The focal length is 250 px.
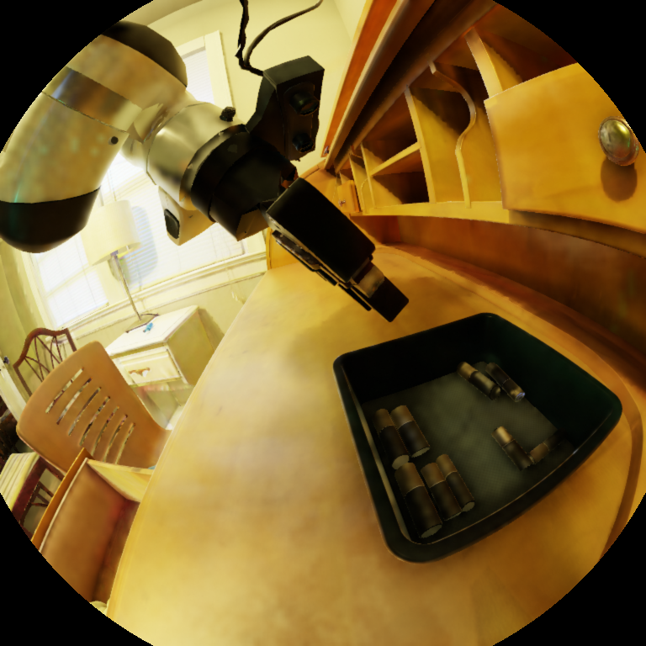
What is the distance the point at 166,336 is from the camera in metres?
0.805

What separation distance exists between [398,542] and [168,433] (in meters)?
0.913

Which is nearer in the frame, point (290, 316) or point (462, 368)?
point (462, 368)

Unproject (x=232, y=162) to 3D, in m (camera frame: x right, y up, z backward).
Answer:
(-0.059, 0.105, -0.135)

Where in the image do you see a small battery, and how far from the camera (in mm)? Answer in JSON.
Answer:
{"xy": [446, 496], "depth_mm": 113}

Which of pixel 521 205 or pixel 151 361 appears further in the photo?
pixel 151 361

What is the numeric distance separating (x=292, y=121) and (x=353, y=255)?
139 millimetres

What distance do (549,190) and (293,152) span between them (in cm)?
22.9

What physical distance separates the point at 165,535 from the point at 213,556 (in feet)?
0.161

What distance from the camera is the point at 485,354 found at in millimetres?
223

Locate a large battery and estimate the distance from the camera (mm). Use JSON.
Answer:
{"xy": [420, 500], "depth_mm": 113}

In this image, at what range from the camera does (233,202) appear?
0.146m

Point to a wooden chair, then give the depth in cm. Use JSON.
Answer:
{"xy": [144, 449], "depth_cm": 58.4}

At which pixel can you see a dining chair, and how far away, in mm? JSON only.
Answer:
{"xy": [45, 330], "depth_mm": 741}

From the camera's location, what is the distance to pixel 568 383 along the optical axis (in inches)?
4.71

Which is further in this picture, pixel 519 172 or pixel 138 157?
pixel 138 157

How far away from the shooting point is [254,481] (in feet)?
0.543

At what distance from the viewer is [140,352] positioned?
0.842 metres

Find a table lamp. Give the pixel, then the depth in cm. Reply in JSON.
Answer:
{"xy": [120, 233], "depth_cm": 80.2}

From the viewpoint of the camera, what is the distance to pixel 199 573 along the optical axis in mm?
92

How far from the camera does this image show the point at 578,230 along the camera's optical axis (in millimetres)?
88

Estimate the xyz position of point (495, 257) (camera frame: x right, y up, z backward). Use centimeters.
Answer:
(32.4, 12.3, -38.6)
